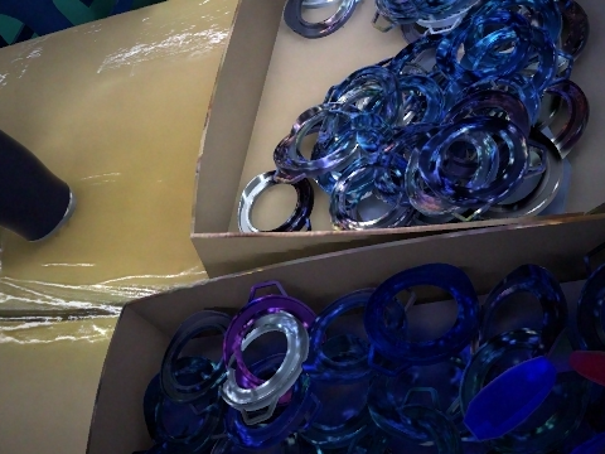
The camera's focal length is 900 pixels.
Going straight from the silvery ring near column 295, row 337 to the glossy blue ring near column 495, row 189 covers 16.2 cm.
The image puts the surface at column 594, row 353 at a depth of 44.8 cm.
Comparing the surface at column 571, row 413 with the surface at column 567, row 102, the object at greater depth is the surface at column 567, row 102.
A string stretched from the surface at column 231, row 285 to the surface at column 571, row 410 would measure 25.2 cm.
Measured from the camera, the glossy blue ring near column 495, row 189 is 58.6 cm away.
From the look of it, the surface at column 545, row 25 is 65.6 cm from the camera.
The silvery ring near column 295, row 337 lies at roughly 58.0 cm from the camera.
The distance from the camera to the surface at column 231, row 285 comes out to 62.9 cm.
